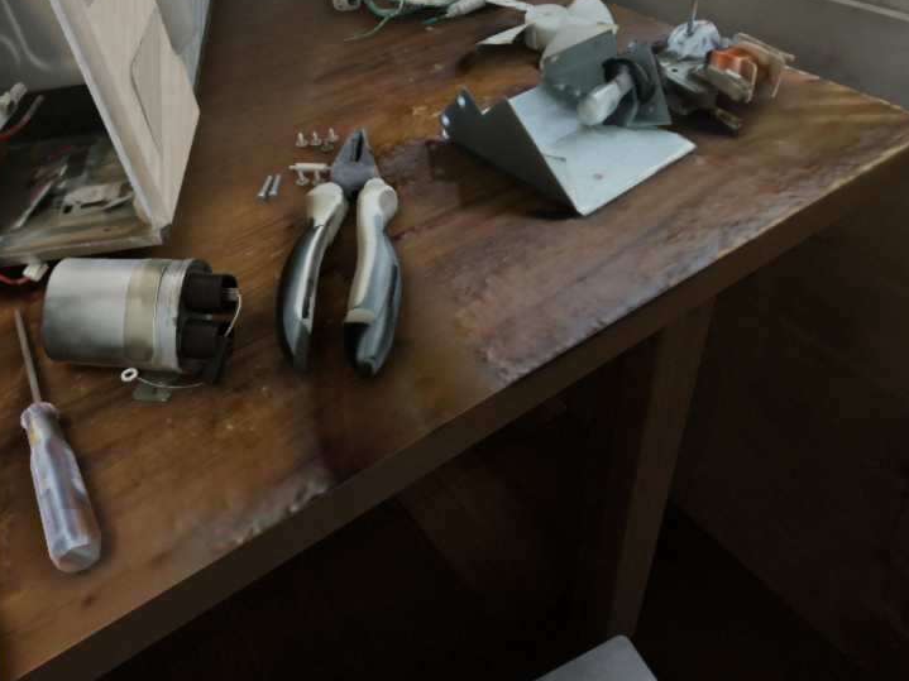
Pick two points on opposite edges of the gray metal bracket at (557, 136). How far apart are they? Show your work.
True span ≈ 11.3 cm
Endpoints: (496, 164), (662, 89)
Span in pixels = √((662 - 496)² + (164 - 89)²) = 182 px
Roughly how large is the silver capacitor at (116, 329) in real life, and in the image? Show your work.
True span ≈ 9.5 cm
Endpoints: (40, 328), (233, 331)
Span in pixels = √((233 - 40)² + (331 - 328)²) = 193 px
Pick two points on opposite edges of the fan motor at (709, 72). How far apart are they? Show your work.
True span ≈ 6.2 cm
Endpoints: (680, 114), (739, 32)
Span in pixels = √((739 - 680)² + (114 - 32)²) = 101 px
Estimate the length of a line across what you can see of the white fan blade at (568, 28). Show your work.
True span ≈ 8.8 cm
Endpoints: (495, 35), (618, 25)
Span in pixels = √((618 - 495)² + (35 - 25)²) = 123 px
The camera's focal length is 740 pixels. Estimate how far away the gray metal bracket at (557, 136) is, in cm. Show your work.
Depth = focal length × true span / span in pixels = 740 × 11.3 / 182 = 45.9 cm
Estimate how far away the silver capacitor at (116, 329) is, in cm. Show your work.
Depth = focal length × true span / span in pixels = 740 × 9.5 / 193 = 36.4 cm
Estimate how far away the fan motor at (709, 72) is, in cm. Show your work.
Depth = focal length × true span / span in pixels = 740 × 6.2 / 101 = 45.4 cm
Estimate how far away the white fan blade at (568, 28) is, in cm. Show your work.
Depth = focal length × true span / span in pixels = 740 × 8.8 / 123 = 52.9 cm
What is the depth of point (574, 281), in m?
0.379
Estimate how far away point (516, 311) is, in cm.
36.7
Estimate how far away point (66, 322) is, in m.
0.352
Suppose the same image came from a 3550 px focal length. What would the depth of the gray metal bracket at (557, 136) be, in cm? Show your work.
Depth = focal length × true span / span in pixels = 3550 × 11.3 / 182 = 220.4 cm
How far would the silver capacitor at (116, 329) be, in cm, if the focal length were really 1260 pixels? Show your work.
Depth = focal length × true span / span in pixels = 1260 × 9.5 / 193 = 62.0 cm
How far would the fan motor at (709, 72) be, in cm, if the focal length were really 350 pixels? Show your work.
Depth = focal length × true span / span in pixels = 350 × 6.2 / 101 = 21.5 cm
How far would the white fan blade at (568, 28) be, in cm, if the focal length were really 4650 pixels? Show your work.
Depth = focal length × true span / span in pixels = 4650 × 8.8 / 123 = 332.7 cm
